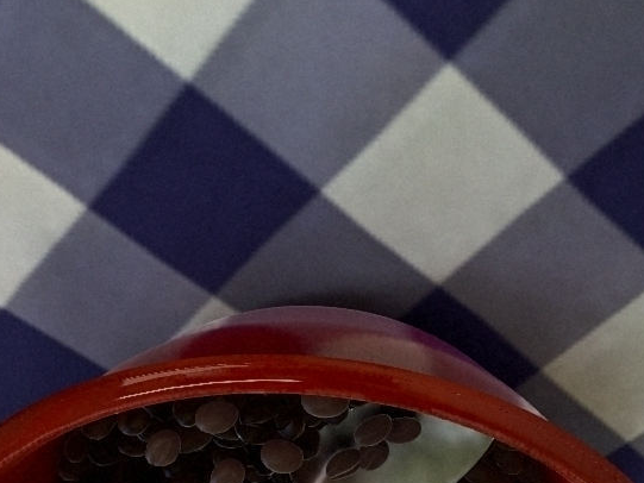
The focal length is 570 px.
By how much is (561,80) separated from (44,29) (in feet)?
0.377

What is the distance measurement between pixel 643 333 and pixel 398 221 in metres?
0.076

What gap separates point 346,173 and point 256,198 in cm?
2.4

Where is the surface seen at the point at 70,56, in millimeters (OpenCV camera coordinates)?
(-56, -42, 127)

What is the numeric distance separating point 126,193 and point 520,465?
123 mm

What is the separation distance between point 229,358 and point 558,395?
11.3 centimetres

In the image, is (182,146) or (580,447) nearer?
(580,447)

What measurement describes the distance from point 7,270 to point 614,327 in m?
0.164

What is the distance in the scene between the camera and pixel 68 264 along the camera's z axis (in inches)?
6.15

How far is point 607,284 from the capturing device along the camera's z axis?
0.481 feet

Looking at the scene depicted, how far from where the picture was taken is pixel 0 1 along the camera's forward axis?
0.400 feet

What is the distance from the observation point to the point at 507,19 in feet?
0.376

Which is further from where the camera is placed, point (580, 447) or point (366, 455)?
point (366, 455)

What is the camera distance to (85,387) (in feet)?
0.327

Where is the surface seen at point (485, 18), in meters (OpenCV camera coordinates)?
(0.035, -0.048, 0.115)

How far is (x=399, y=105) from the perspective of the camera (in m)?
0.126

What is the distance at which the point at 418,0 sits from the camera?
0.375 feet

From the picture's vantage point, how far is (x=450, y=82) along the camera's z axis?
4.83 inches

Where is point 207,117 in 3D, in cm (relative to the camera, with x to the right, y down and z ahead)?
(-2.6, -2.9, 13.2)

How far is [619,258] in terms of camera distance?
0.142m
